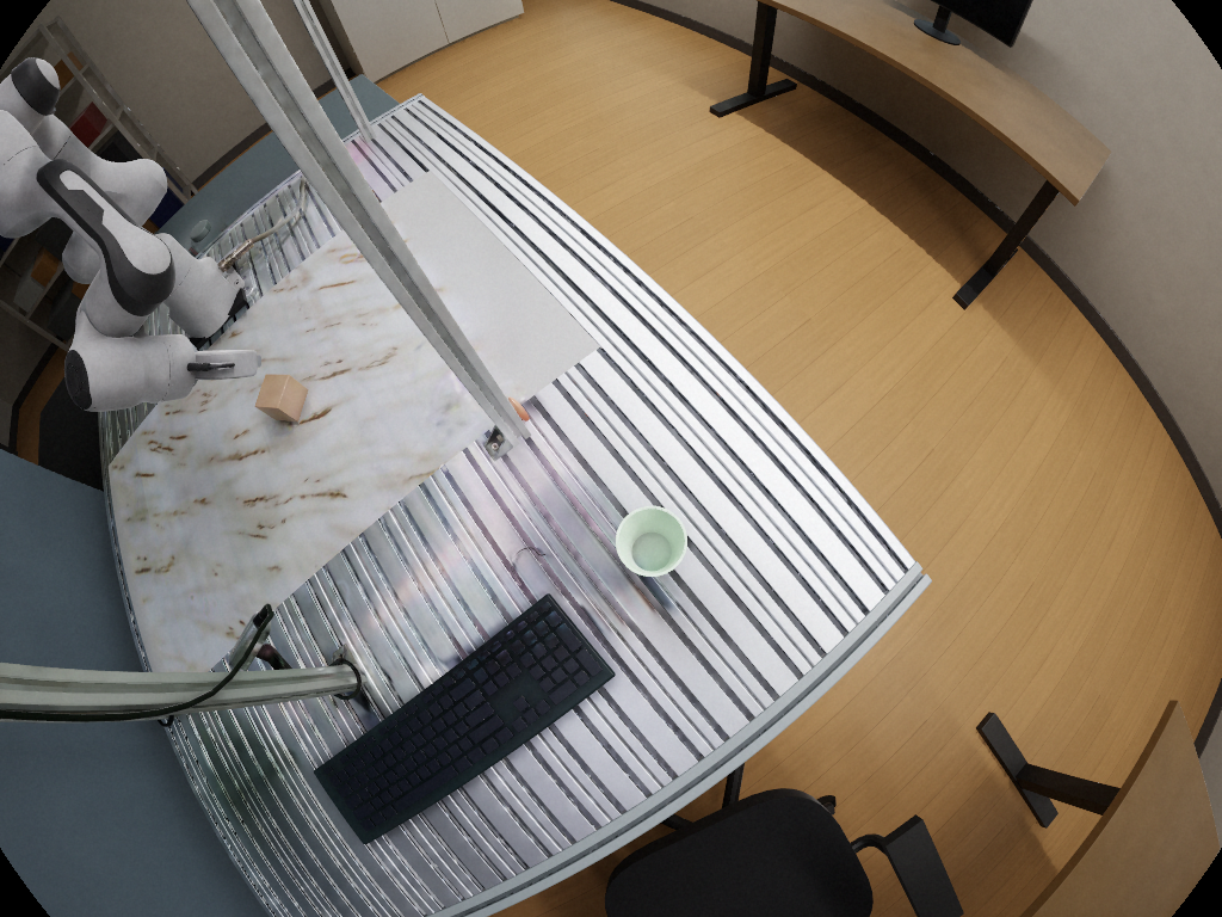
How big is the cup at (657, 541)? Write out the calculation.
Physical span ≈ 7.8 cm
Edges: (615, 541), (687, 541)
Span in the image = 687 - 615 = 72 px
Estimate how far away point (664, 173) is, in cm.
182.1
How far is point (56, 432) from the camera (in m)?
0.898
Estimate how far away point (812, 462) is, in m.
0.651
